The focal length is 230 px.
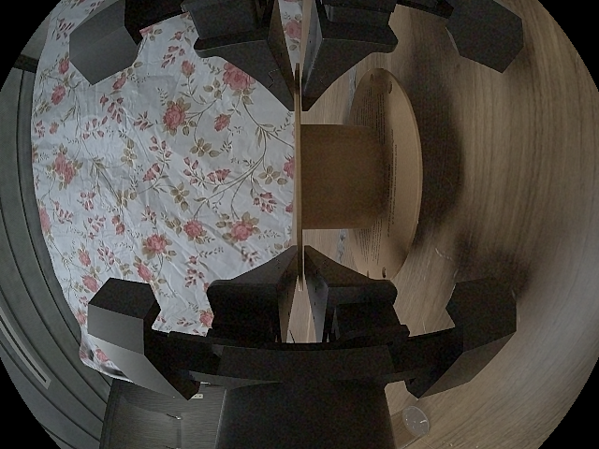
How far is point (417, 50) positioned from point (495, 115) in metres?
0.10

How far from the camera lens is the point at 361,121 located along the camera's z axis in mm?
197

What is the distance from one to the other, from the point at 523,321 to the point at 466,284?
0.276 feet

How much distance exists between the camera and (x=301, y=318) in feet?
1.84

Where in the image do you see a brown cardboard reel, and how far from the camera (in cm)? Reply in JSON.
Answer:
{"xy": [371, 161], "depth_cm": 15.3}

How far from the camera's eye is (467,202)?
13.3cm

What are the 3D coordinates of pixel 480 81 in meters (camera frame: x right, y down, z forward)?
(0.128, -0.101, 0.100)

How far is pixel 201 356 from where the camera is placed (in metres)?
0.07

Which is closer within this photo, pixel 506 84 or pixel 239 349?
pixel 239 349

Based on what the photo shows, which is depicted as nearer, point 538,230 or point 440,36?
point 538,230

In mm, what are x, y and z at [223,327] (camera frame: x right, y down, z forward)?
(-31, 42, 82)

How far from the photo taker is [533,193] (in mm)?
82

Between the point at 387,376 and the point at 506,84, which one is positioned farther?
the point at 506,84

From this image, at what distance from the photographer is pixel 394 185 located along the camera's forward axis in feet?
0.44

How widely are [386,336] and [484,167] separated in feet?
0.44

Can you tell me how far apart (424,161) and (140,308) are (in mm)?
215

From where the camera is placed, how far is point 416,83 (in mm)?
161

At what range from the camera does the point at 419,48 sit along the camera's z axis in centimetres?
14.3
